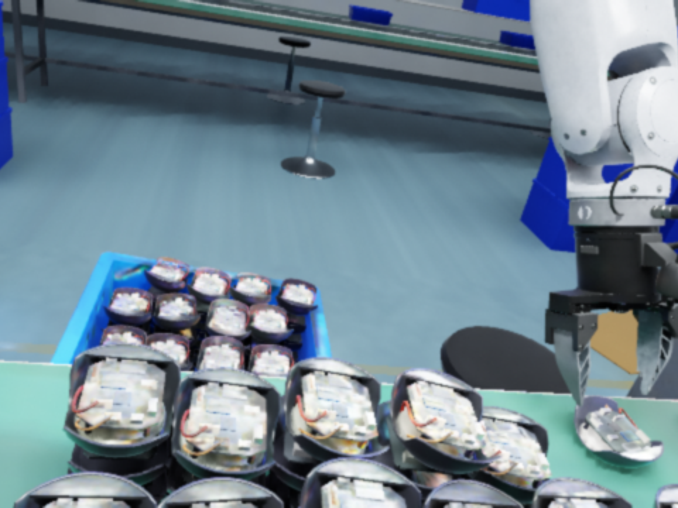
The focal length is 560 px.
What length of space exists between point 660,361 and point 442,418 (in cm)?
30.9

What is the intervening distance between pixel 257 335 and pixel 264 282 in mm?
134

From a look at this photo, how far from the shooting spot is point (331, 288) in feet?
7.519

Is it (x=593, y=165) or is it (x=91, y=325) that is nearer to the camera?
(x=593, y=165)

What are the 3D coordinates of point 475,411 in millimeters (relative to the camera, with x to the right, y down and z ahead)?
(96, 113, 407)

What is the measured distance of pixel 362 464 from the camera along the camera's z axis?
1.050 ft

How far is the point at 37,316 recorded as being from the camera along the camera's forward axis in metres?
1.764

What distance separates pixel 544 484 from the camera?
0.340 m

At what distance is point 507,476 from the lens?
40.8 centimetres

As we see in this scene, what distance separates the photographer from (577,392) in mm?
523

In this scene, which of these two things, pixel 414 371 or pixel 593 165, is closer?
pixel 414 371

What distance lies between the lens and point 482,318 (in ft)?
7.623

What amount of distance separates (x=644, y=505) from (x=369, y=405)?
1.057 feet

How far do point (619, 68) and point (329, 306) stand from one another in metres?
1.689

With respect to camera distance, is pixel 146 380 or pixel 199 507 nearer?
pixel 199 507

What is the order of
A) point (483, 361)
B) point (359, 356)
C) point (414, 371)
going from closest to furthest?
point (414, 371) → point (483, 361) → point (359, 356)

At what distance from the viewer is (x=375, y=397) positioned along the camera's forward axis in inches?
15.50

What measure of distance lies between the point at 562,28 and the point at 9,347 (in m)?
1.700

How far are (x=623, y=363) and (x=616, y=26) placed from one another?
2.046 m

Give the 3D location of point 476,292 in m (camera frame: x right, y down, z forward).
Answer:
(0.599, 0.171, 2.505)

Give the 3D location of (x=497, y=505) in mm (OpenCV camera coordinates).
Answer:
(89, 142, 323)

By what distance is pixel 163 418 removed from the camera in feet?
1.142

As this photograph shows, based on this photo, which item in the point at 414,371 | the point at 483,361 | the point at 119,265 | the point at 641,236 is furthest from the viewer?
the point at 483,361
